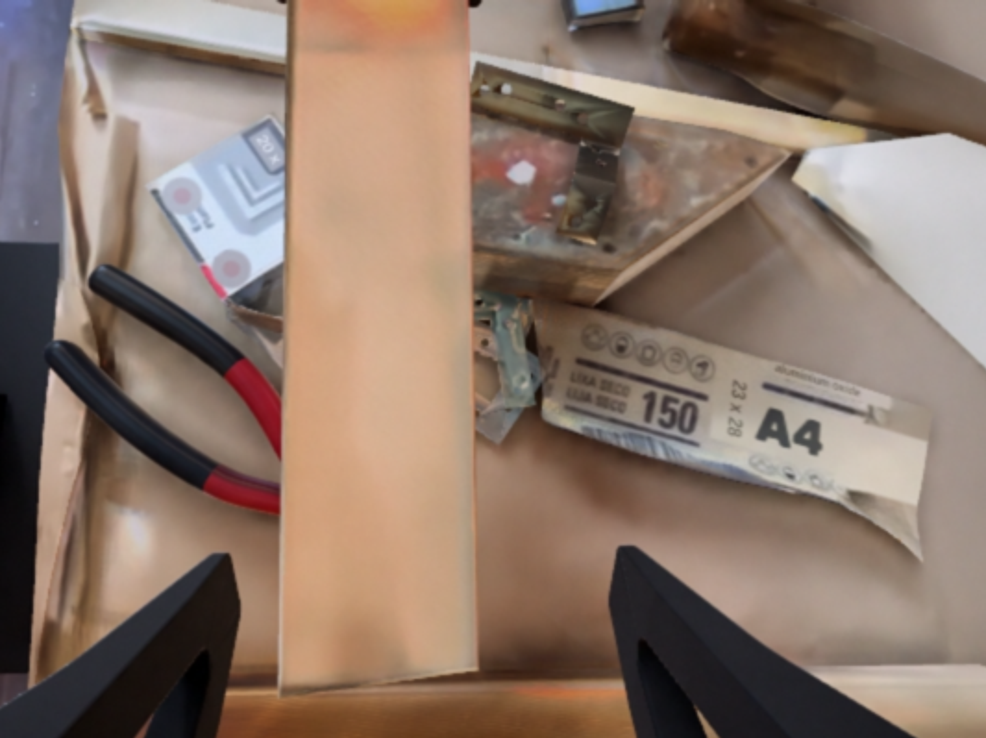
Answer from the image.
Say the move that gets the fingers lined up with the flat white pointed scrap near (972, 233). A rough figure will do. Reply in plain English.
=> Getting the TCP in line with the flat white pointed scrap near (972, 233) takes 24 cm right and 1 cm up.
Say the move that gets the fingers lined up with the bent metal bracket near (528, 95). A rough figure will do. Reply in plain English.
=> Getting the TCP in line with the bent metal bracket near (528, 95) takes 4 cm right and 7 cm up.
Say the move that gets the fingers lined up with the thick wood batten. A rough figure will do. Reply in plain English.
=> Getting the TCP in line with the thick wood batten takes 2 cm left and 3 cm up.
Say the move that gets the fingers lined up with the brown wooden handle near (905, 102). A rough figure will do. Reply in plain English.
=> Getting the TCP in line with the brown wooden handle near (905, 102) takes 21 cm right and 6 cm up.
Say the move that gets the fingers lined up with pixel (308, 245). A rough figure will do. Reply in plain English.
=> Getting the TCP in line with pixel (308, 245) takes 3 cm left and 4 cm up.
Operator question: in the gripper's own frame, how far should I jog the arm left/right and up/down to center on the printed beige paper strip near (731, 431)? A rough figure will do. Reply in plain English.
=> The in-plane displacement from the gripper axis to the printed beige paper strip near (731, 431) amounts to 13 cm right and 6 cm down.
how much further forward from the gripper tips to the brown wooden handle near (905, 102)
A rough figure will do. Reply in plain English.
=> The axial distance from the jaws to the brown wooden handle near (905, 102) is 21 cm.
